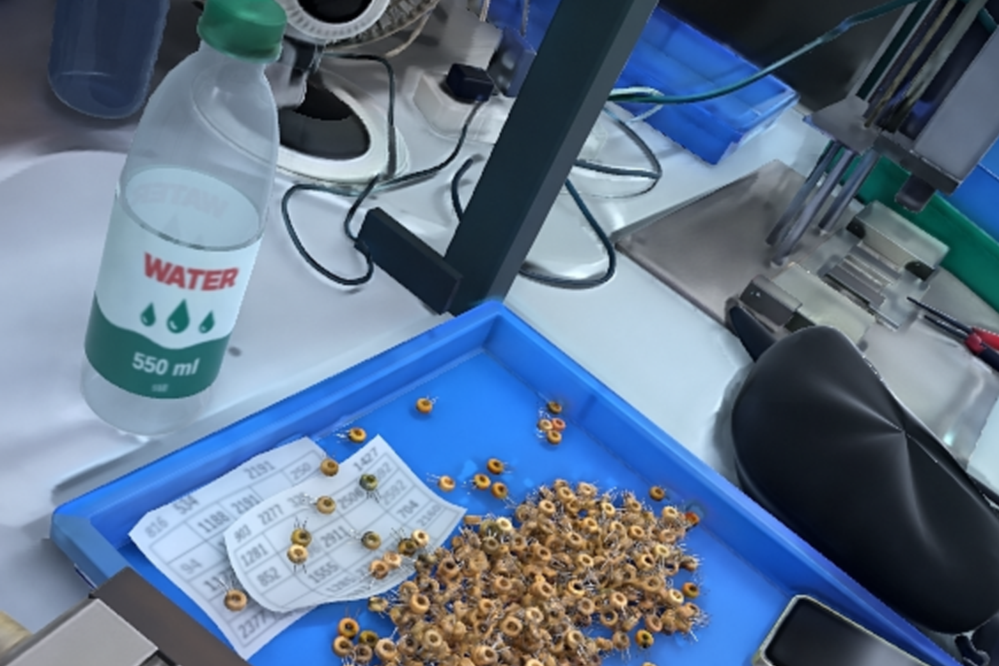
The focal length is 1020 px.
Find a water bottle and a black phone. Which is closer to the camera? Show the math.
Water bottle: at (174, 340), depth ≈ 47.0 cm
Black phone: at (810, 636), depth ≈ 57.9 cm
Compare the depths: 47.0 < 57.9
Closer to the camera: water bottle
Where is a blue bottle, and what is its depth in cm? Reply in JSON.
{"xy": [103, 57], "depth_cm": 68.4}
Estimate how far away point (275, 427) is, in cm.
51.2
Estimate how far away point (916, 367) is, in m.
0.933
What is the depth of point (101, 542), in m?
0.418
